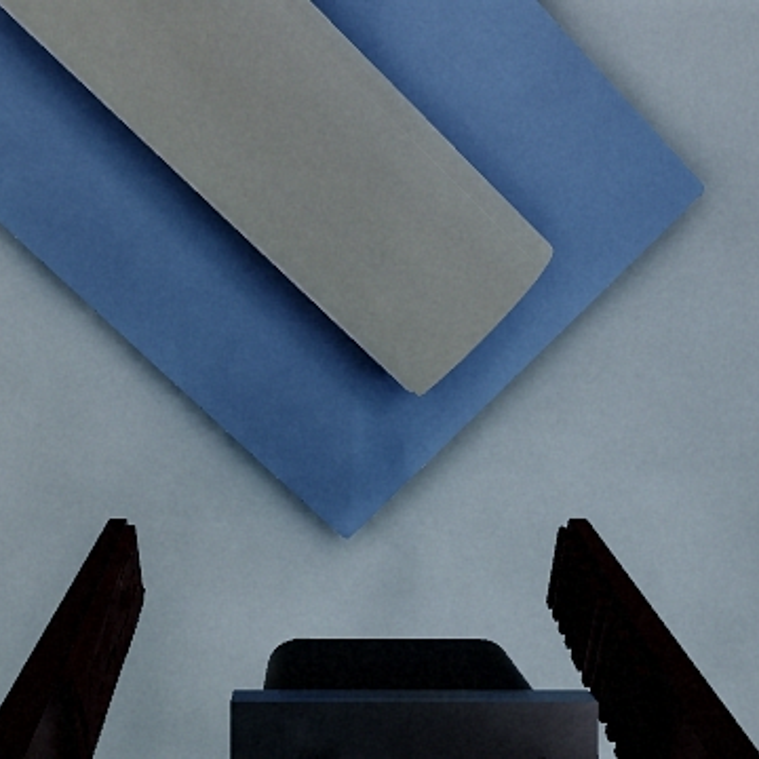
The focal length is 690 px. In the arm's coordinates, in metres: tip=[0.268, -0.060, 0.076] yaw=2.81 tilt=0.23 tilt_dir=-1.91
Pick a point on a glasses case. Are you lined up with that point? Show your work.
Glasses case: pixel (422, 298)
Going straight down, the gripper lands at: (338, 480)
Offset right in the image ≈ 0.020 m
Offset up in the image ≈ 0.056 m
Image right, in the arm's axes = (cos(yaw), sin(yaw)) = (cos(2.81), sin(2.81)) = (-0.946, 0.326)
Image up, in the arm's axes = (-sin(yaw), cos(yaw)) = (-0.326, -0.946)
Move = offset right × image right + offset up × image up = 0.020 × (-0.946, 0.326) + 0.056 × (-0.326, -0.946) = (-0.037, -0.046) m
New position = tip + move = (0.268, -0.060) + (-0.037, -0.046) = (0.231, -0.106) m
Length of the move = √((-0.037)² + (-0.046)²) = 0.059 m
Lined up (within 0.02 m)? 0.059 ≥ 0.02, so no
